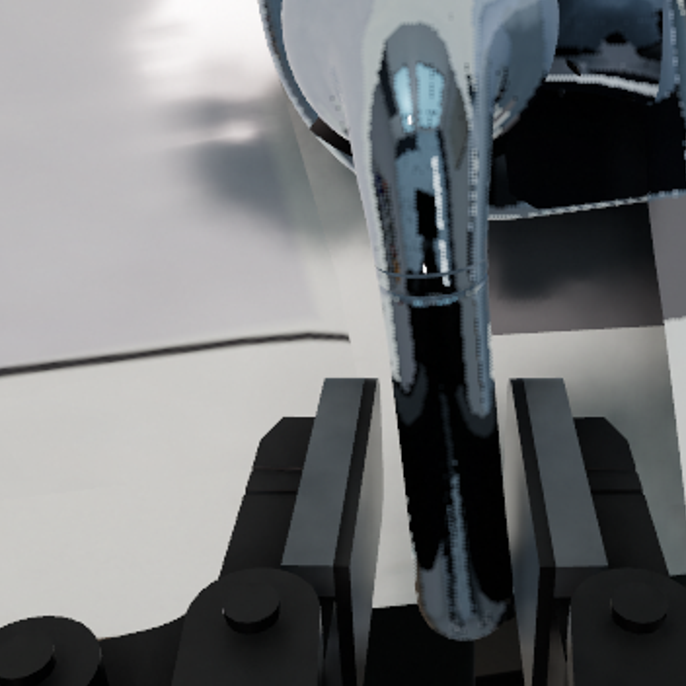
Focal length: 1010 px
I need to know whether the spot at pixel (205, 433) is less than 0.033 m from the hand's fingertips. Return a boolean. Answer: false
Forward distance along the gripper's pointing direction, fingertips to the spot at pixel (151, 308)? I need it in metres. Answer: 0.054 m
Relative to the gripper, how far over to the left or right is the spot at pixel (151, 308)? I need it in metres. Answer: 0.051 m to the left
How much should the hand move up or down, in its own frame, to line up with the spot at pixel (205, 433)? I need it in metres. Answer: 0.033 m down
